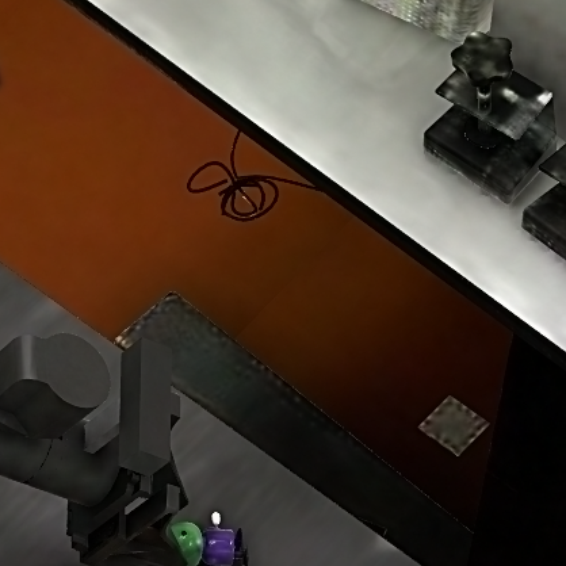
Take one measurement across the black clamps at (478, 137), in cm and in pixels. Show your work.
Physical span ≈ 9.4 cm
Edge pixels: (456, 171), (521, 75)
Span in the image = sqrt((521 - 456)^2 + (171 - 75)^2) = 116 px
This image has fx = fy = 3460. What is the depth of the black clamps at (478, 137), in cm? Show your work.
Distance = focal length * physical span / span in the image = 3460 * 9.4 / 116 = 280.4 cm
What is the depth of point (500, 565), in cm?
313.3
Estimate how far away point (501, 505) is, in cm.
305.6
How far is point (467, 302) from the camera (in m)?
3.491
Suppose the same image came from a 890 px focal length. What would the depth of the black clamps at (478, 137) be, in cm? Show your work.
Distance = focal length * physical span / span in the image = 890 * 9.4 / 116 = 72.1 cm
